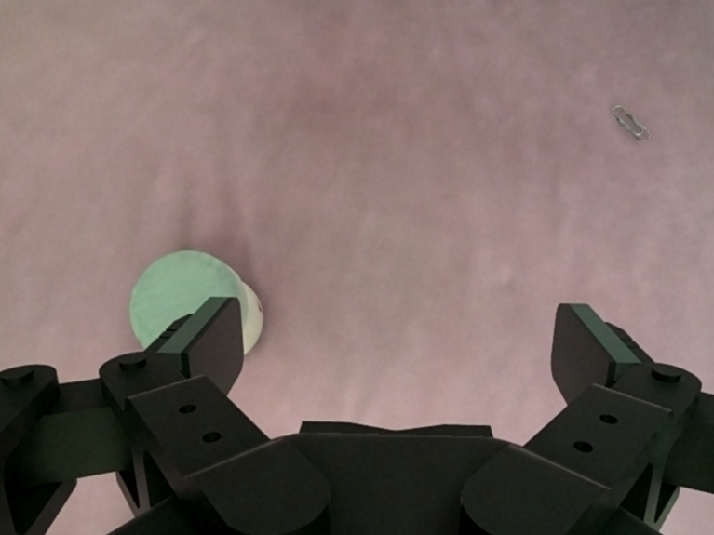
At what distance from the camera does the spot at pixel [261, 406] appear? No need to be exact. Tell me briefly. Answer: Estimated at 30 centimeters.
What's the distance from my viewpoint to the spot at pixel [687, 180]? No need to be exact. Tell me briefly. Answer: I'd say 30 centimeters.
Now find how far the spot at pixel [687, 180] is from the spot at pixel [443, 483]. No need to be exact. Tell me briefly. Answer: About 29 centimeters, straight-line.
I'd like to know which is nearer the camera: the spot at pixel [443, 483] or the spot at pixel [226, 207]. Tell me briefly. Answer: The spot at pixel [443, 483] is closest.
distance from camera to the spot at pixel [680, 131]? No need to be exact. Tell me briefly. Answer: 30 centimeters from the camera.
i need the depth for the spot at pixel [139, 523]
No need to be exact. Tell me briefly. Answer: I'd estimate 7 centimeters.
Estimate depth: the spot at pixel [616, 453]. No need to be exact. Tell me briefly. Answer: It's 7 centimeters away.
